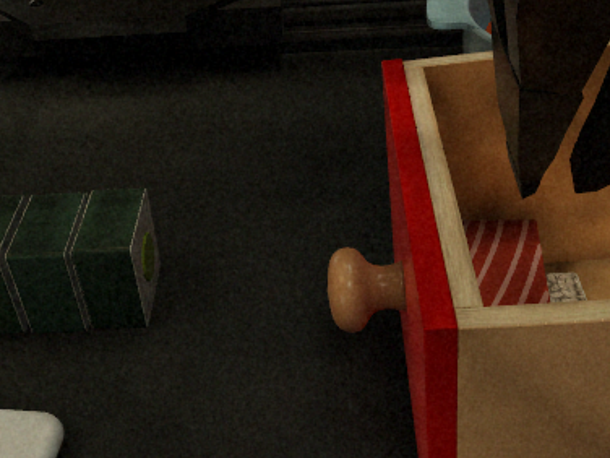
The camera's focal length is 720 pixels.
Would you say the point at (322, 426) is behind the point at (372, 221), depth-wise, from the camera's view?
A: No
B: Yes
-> A
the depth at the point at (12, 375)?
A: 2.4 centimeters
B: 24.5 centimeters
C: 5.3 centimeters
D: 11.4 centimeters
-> B
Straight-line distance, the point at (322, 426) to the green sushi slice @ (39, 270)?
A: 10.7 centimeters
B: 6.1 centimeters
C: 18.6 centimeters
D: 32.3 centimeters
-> A
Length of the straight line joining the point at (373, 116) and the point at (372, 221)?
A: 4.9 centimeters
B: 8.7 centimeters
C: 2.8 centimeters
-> B
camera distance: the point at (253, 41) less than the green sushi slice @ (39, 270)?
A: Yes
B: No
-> B
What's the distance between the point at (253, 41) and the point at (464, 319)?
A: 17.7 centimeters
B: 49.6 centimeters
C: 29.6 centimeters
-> C
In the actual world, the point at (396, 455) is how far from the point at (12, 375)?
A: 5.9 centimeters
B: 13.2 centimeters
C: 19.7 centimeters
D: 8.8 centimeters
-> B
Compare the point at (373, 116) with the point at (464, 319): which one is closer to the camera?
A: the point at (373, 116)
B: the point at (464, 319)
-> B
